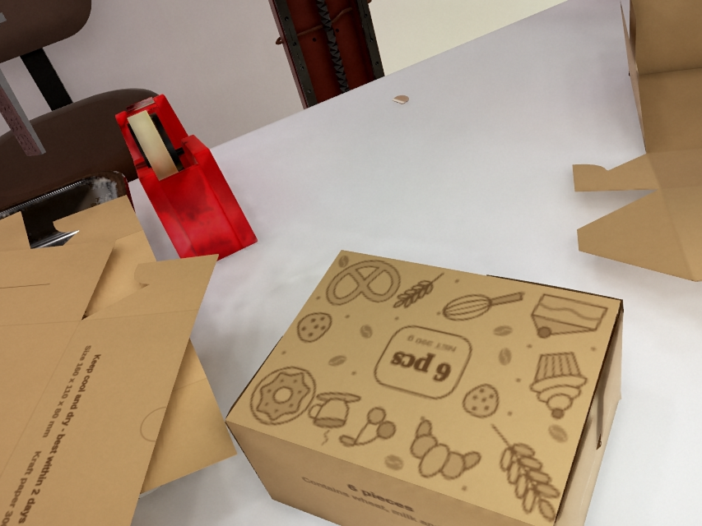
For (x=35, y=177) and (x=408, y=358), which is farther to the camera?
(x=35, y=177)

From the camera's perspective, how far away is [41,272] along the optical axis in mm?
464

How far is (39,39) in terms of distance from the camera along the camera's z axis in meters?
1.684

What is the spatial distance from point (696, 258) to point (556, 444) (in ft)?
0.546

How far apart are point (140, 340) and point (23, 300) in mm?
102

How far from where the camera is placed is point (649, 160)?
0.521m

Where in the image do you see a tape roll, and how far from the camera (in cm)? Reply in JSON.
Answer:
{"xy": [159, 140], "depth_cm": 52.7}

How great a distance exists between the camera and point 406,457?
0.302 metres

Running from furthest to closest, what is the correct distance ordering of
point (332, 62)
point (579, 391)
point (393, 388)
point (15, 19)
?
point (15, 19) > point (332, 62) > point (393, 388) > point (579, 391)

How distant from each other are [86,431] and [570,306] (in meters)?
0.251

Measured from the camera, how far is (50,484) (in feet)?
1.093

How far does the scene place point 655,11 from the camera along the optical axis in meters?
0.585

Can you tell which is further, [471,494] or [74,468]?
[74,468]

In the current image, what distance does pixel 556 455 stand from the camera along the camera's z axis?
285mm

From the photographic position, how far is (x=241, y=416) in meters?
0.343

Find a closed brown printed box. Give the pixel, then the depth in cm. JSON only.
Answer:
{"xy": [418, 431], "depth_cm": 31.0}

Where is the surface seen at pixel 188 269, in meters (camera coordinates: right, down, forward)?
(-0.105, 0.004, 0.448)

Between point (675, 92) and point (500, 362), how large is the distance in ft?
1.268

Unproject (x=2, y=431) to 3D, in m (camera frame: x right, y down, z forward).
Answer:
(-0.181, 0.088, 0.364)
